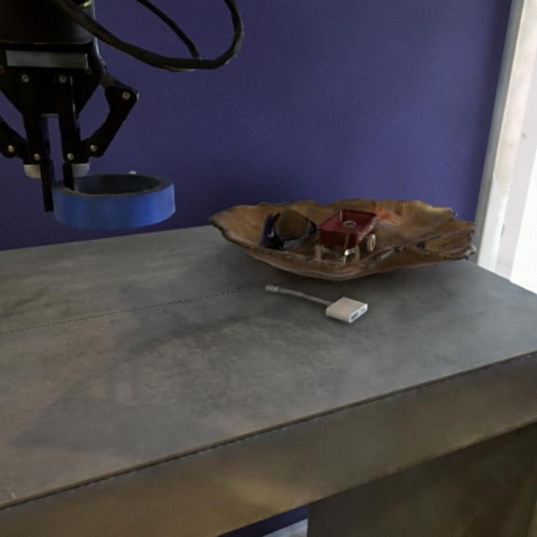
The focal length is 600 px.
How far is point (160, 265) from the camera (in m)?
0.701
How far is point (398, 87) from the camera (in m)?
0.957
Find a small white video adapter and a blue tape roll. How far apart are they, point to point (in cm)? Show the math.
Small white video adapter: at (350, 309), depth ≈ 58.5 cm
Blue tape roll: at (127, 202), depth ≈ 44.6 cm
Gap across the image ≈ 20.4 cm
Depth gap = 58.5 - 44.6 = 13.9 cm
Straight-line distance = √(gap across the image² + depth gap²) = √(20.4² + 13.9²) = 24.7 cm
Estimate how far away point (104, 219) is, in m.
0.446
